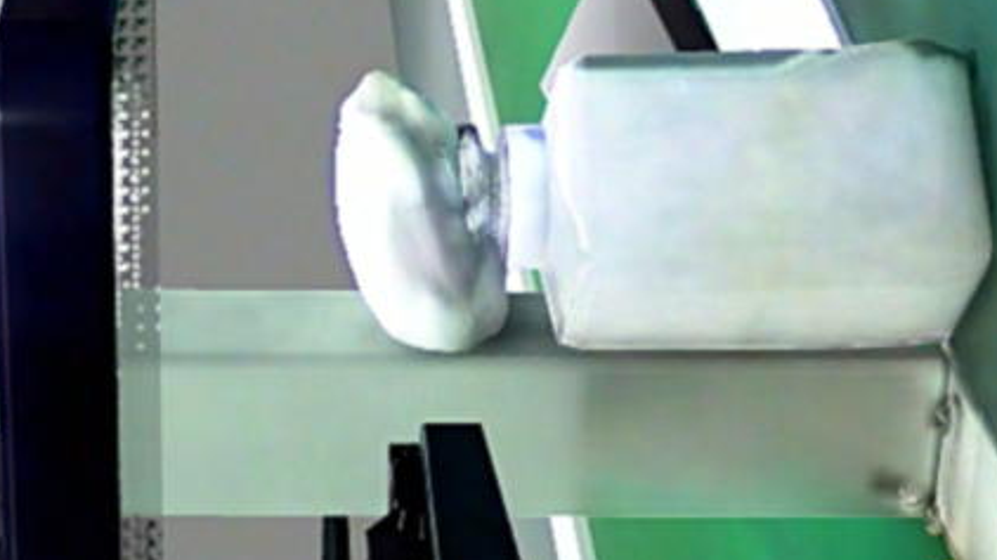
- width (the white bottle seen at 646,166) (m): 0.084
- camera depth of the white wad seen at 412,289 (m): 0.738
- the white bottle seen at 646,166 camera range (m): 0.717
